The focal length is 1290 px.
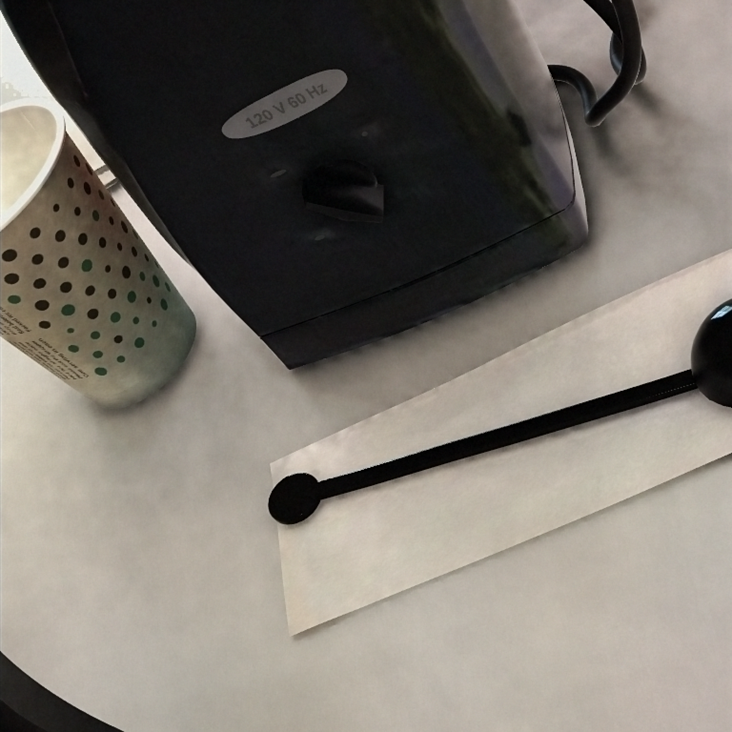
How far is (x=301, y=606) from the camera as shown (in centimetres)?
44.5

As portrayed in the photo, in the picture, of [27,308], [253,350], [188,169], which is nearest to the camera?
[188,169]

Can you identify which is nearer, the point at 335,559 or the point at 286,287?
the point at 335,559

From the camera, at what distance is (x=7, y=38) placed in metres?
0.88

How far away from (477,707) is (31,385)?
305mm

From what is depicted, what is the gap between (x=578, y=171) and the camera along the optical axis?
0.50m

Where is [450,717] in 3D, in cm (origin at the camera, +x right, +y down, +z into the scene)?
(2.6, 10.7, 39.4)

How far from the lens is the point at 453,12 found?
16.00 inches

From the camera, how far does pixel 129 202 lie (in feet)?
2.19

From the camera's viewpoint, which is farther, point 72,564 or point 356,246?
point 72,564

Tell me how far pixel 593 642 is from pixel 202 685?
0.14 meters

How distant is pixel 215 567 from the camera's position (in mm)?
480

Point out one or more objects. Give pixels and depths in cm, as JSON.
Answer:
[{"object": "black cable", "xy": [626, 35], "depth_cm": 44.3}, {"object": "black coffee scoop", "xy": [718, 325], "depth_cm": 40.4}, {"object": "napkin", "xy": [394, 527], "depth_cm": 44.7}]

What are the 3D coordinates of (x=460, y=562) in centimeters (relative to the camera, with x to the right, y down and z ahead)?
(3.1, 6.5, 42.5)

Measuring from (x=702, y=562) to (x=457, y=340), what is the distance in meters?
0.14

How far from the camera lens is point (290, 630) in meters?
0.44

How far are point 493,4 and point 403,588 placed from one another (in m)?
0.20

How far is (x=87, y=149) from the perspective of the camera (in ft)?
2.25
